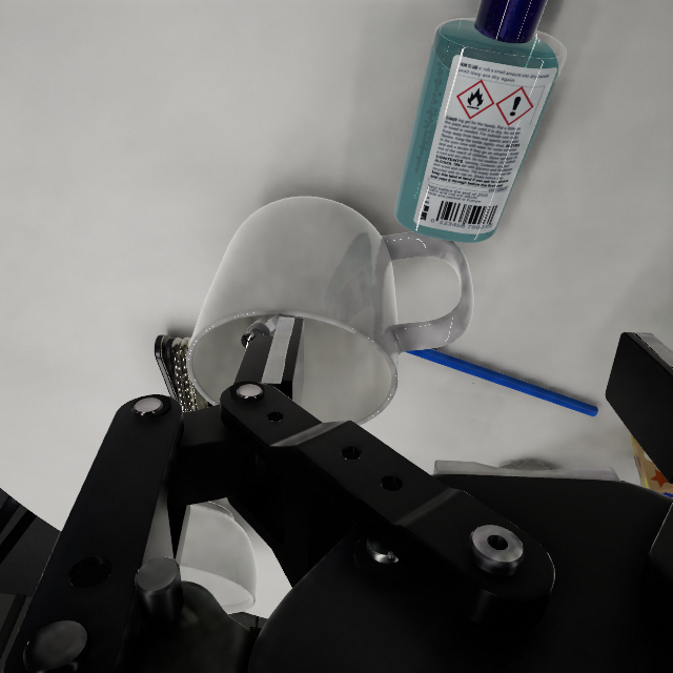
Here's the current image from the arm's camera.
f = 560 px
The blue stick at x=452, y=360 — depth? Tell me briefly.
Roughly 36.9 cm.
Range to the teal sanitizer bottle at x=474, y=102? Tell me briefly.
I'd say 21.3 cm.
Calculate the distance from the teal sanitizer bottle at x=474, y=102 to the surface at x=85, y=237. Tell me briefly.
Straight line: 22.7 cm.
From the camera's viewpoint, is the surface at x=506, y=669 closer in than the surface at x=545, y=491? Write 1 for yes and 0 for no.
1
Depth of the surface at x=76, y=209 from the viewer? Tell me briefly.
I'd estimate 30.8 cm.
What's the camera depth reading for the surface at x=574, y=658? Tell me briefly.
Depth: 6.6 cm.
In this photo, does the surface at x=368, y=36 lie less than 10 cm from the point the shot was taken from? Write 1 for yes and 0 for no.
0
